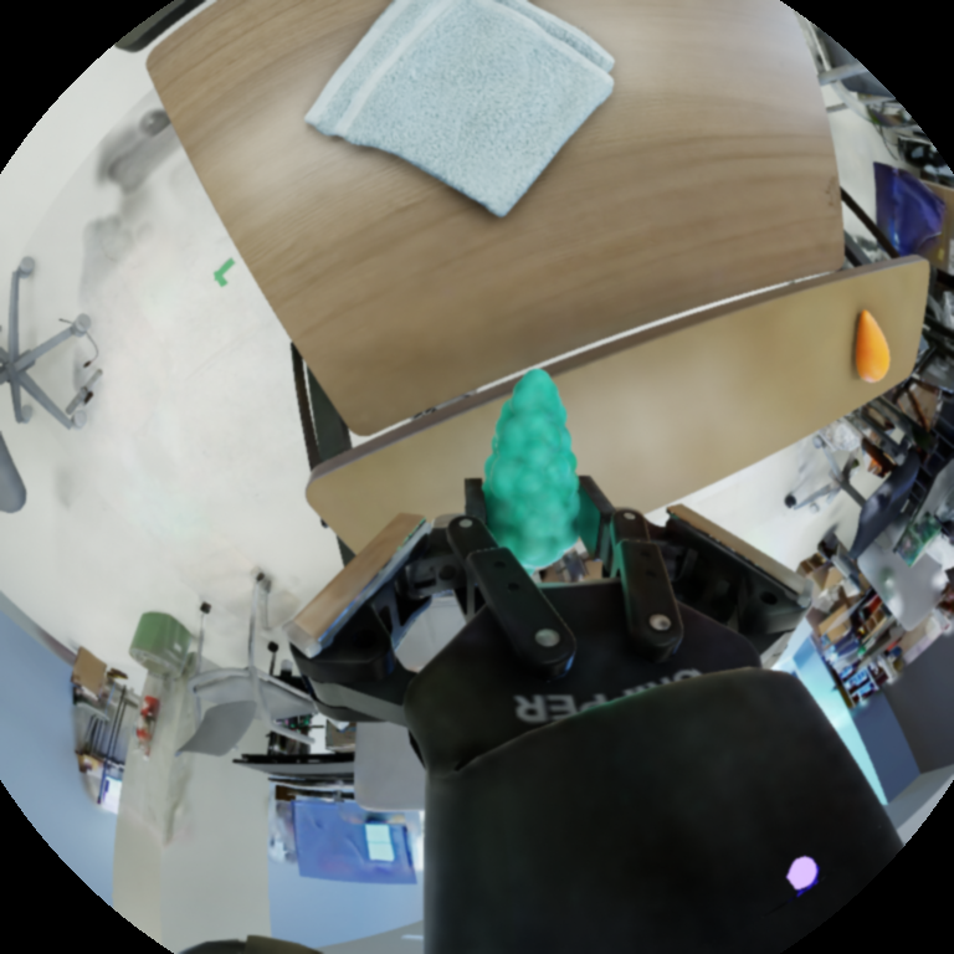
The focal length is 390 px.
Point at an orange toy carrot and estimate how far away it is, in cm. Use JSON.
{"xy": [873, 359], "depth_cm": 19.4}
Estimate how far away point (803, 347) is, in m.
0.208
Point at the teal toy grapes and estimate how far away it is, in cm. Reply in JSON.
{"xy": [523, 487], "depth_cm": 13.6}
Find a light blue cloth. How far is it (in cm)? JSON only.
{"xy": [417, 75], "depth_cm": 16.3}
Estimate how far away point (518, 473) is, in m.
0.135
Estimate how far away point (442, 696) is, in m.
0.066
